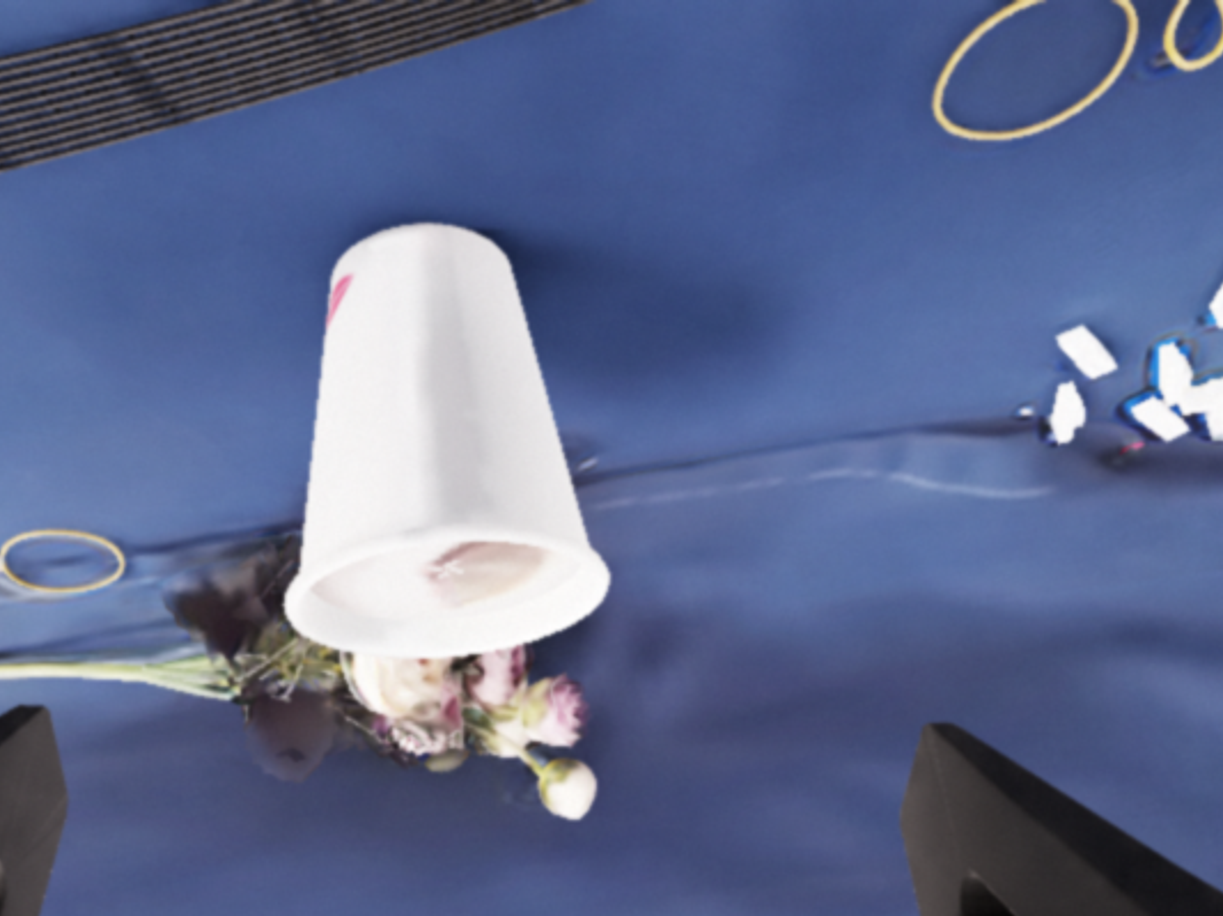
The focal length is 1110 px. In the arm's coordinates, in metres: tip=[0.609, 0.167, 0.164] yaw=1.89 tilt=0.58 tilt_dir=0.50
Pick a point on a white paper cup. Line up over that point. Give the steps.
White paper cup: pixel (437, 400)
Spot straight below the gripper: above the picture
Error right in the picture: about -0.001 m
Error up in the picture: about -0.088 m
Picture right, in the arm's axes = (cos(yaw), sin(yaw)) = (cos(1.89), sin(1.89)) = (-0.314, 0.949)
Picture up, in the arm's axes = (-sin(yaw), cos(yaw)) = (-0.949, -0.314)
Move = error right * picture right + error up * picture up = -0.001 * (-0.314, 0.949) + (-0.088) * (-0.949, -0.314) = (0.084, 0.027) m
New position = tip + move = (0.609, 0.167) + (0.084, 0.027) = (0.693, 0.194) m
Distance to move = sqrt(0.084^2 + 0.027^2) = 0.088 m
Lined up to begin with (within 0.02 m)? 0.088 >= 0.02, so no
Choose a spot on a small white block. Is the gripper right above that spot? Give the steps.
Small white block: pixel (1095, 354)
Spot straight below the gripper: above the picture
Error right in the picture: about 0.206 m
Error up in the picture: about -0.167 m
Picture right, in the arm's axes = (cos(yaw), sin(yaw)) = (cos(1.89), sin(1.89)) = (-0.314, 0.949)
Picture up, in the arm's axes = (-sin(yaw), cos(yaw)) = (-0.949, -0.314)
Move = error right * picture right + error up * picture up = 0.206 * (-0.314, 0.949) + (-0.167) * (-0.949, -0.314) = (0.094, 0.248) m
New position = tip + move = (0.609, 0.167) + (0.094, 0.248) = (0.703, 0.415) m
Distance to move = sqrt(0.094^2 + 0.248^2) = 0.265 m
Lined up (within 0.02 m)? 0.265 >= 0.02, so no
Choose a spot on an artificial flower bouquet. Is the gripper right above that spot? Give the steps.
Artificial flower bouquet: pixel (292, 669)
Spot straight below the gripper: above the picture
Error right in the picture: about -0.054 m
Error up in the picture: about -0.251 m
Picture right, in the arm's axes = (cos(yaw), sin(yaw)) = (cos(1.89), sin(1.89)) = (-0.314, 0.949)
Picture up, in the arm's axes = (-sin(yaw), cos(yaw)) = (-0.949, -0.314)
Move = error right * picture right + error up * picture up = -0.054 * (-0.314, 0.949) + (-0.251) * (-0.949, -0.314) = (0.255, 0.028) m
New position = tip + move = (0.609, 0.167) + (0.255, 0.028) = (0.864, 0.195) m
Distance to move = sqrt(0.255^2 + 0.028^2) = 0.257 m
Lined up (within 0.02 m)? 0.257 >= 0.02, so no
